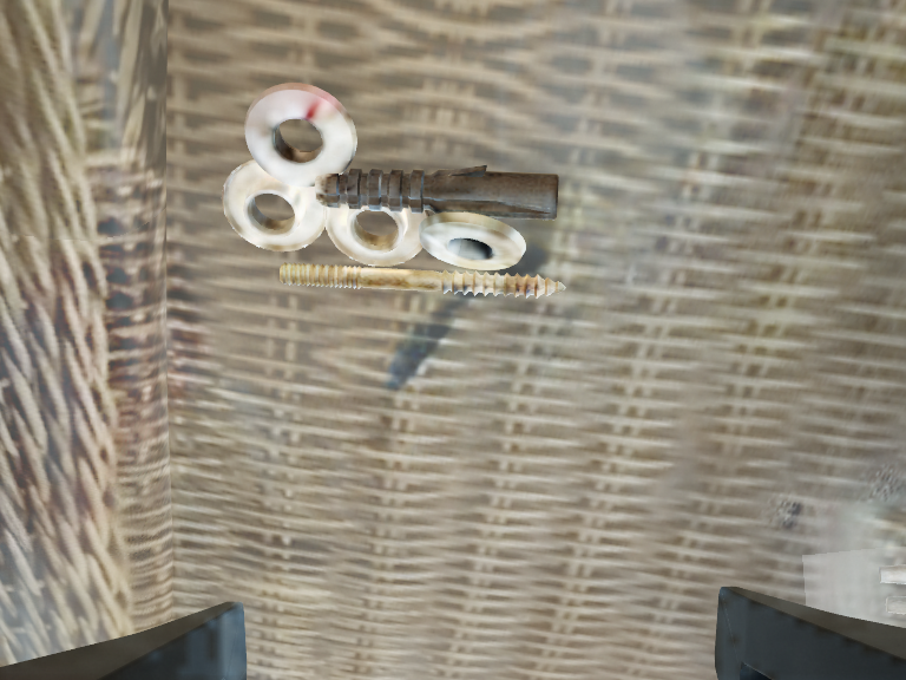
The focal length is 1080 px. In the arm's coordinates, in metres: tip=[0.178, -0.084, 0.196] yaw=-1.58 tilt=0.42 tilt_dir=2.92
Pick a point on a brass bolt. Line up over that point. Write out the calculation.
Brass bolt: pixel (458, 283)
Spot straight below the gripper: (510, 287)
Error right in the image ~ -0.012 m
Error up in the image ~ 0.001 m
Image right, in the arm's axes = (cos(yaw), sin(yaw)) = (cos(-1.58), sin(-1.58)) = (-0.009, -1.000)
Image up, in the arm's axes = (-sin(yaw), cos(yaw)) = (1.000, -0.009)
Move = error right * image right + error up * image up = -0.012 * (-0.009, -1.000) + 0.001 * (1.000, -0.009) = (0.001, 0.012) m
New position = tip + move = (0.178, -0.084) + (0.001, 0.012) = (0.179, -0.072) m
Length of the move = sqrt(0.001**2 + 0.012**2) = 0.012 m
Lined up before moving (within 0.02 m)? 0.012 < 0.02, so yes
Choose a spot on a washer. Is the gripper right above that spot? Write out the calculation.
Washer: pixel (337, 141)
Spot straight below the gripper: (510, 287)
Error right in the image ~ -0.037 m
Error up in the image ~ 0.037 m
Image right, in the arm's axes = (cos(yaw), sin(yaw)) = (cos(-1.58), sin(-1.58)) = (-0.009, -1.000)
Image up, in the arm's axes = (-sin(yaw), cos(yaw)) = (1.000, -0.009)
Move = error right * image right + error up * image up = -0.037 * (-0.009, -1.000) + 0.037 * (1.000, -0.009) = (0.037, 0.037) m
New position = tip + move = (0.178, -0.084) + (0.037, 0.037) = (0.215, -0.047) m
Length of the move = sqrt(0.037**2 + 0.037**2) = 0.052 m
Lined up (within 0.02 m)? 0.052 >= 0.02, so no
